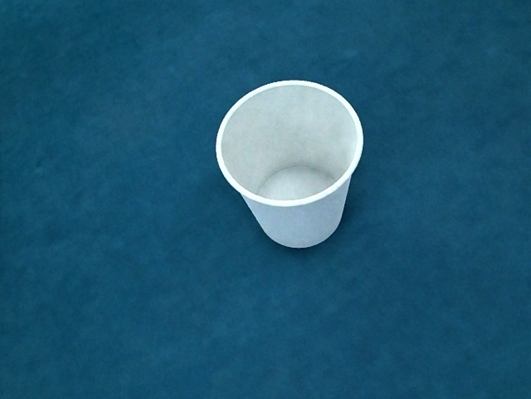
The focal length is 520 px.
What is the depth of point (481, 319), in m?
0.286
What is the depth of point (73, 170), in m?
0.367
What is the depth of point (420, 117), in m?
0.349
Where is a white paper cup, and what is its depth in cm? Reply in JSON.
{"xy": [289, 177], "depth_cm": 33.5}
